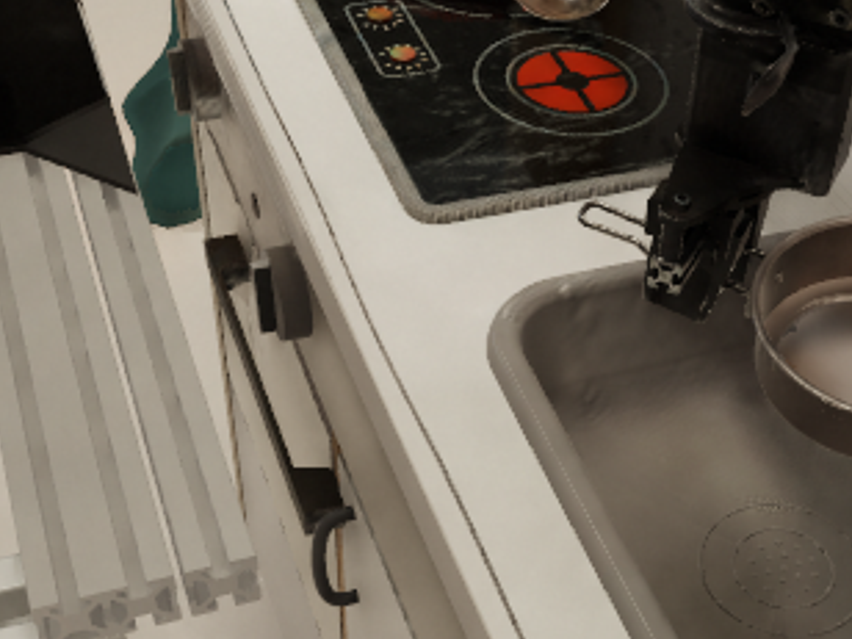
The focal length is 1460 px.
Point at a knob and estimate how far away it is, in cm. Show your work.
Location: (200, 95)
Endpoints: (187, 39), (201, 121)
Size in the image = √((201 - 187)² + (121 - 39)²) = 83 px
Actual size ≈ 4.1 cm
Depth = focal length · actual size / size in the image = 1460 · 4.1 / 83 = 72.1 cm
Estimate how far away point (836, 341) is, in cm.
49.4
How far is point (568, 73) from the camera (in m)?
0.683
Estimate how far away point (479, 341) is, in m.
0.553
